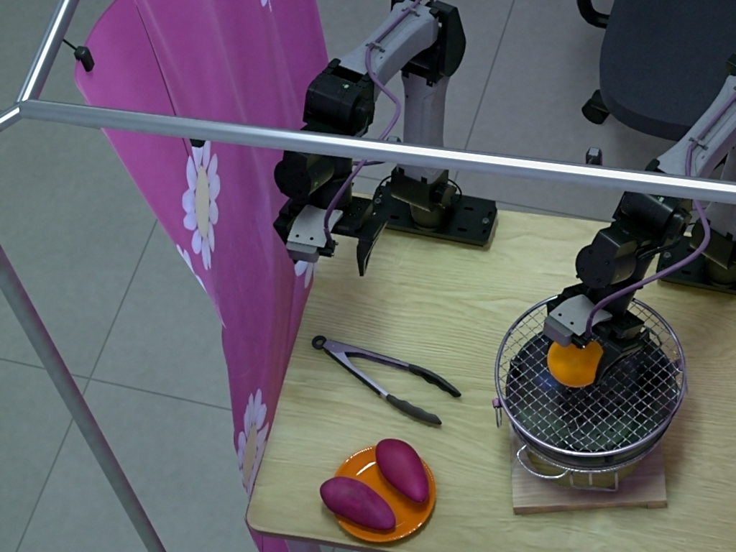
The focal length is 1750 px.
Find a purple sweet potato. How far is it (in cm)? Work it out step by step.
Pixel: (354, 504)
Edge pixels: (322, 484), (395, 521)
Apparent size = sqrt((395 - 322)^2 + (521 - 484)^2) = 82 px
Actual size: about 11.7 cm
Depth = focal length * actual size / apparent size = 1750 * 11.7 / 82 = 249.7 cm
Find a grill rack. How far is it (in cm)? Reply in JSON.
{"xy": [629, 446], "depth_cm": 234.5}
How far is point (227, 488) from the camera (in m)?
3.41
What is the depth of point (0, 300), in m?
3.70
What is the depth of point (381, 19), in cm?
398.7
